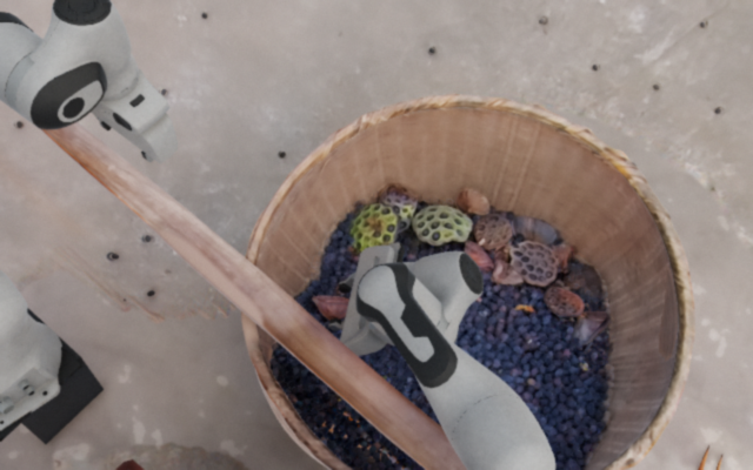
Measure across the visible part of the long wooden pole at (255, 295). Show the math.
True size ≈ 6.4 cm
Opposite edges: (242, 311), (270, 279)
Apparent size = √((270 - 242)² + (311 - 279)²) = 43 px
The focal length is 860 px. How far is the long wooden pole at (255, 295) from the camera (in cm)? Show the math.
Depth = focal length × true size / apparent size = 860 × 6.4 / 43 = 128.0 cm
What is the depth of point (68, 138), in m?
1.369
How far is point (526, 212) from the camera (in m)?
1.644
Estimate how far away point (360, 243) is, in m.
1.604
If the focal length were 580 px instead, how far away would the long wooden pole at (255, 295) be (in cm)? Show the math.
Depth = focal length × true size / apparent size = 580 × 6.4 / 43 = 86.3 cm
